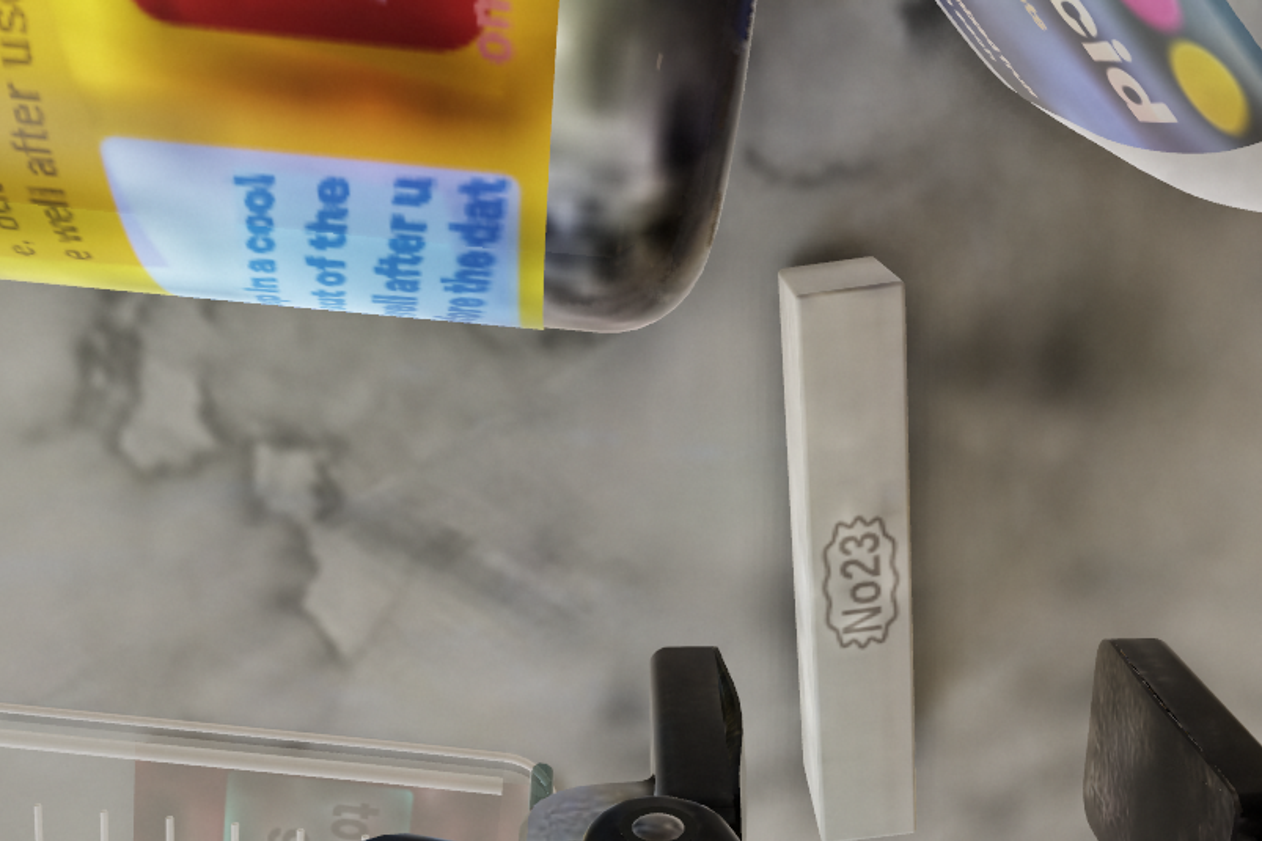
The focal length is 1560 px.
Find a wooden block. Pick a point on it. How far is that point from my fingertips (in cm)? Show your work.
Where the fingertips would meet: pixel (904, 718), depth ≈ 17.0 cm
Wooden block: pixel (871, 585), depth ≈ 19.5 cm
Ahead = object depth - fingertip depth = 19.5 - 17.0 = 2.5 cm
Right of the fingertips ≈ 0.0 cm
Down from the fingertips ≈ -1.5 cm
Total distance = √(ahead² + right² + down²) = √(2.5² + 0.0² + (-1.5)²) = 2.9 cm
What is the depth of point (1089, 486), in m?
0.22
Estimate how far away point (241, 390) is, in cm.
21.1
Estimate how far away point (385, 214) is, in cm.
13.4
